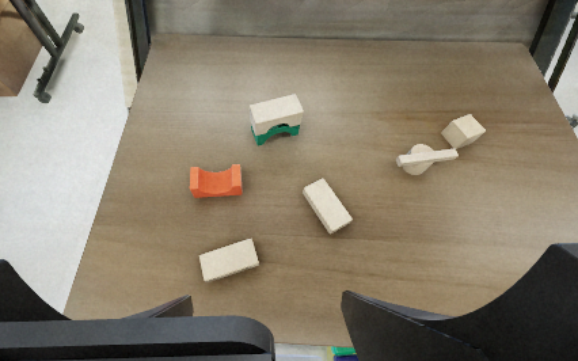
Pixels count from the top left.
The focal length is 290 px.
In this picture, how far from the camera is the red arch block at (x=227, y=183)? 354 millimeters
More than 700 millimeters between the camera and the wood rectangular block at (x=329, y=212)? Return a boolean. false
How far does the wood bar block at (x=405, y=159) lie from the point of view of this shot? 361 millimeters
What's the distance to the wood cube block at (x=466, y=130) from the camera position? 401 millimeters
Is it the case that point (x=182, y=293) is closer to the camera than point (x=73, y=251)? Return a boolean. true
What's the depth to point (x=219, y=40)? 483 millimeters
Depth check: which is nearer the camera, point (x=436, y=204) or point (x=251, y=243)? point (x=251, y=243)
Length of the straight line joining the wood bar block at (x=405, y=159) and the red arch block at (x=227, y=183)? 212 millimeters
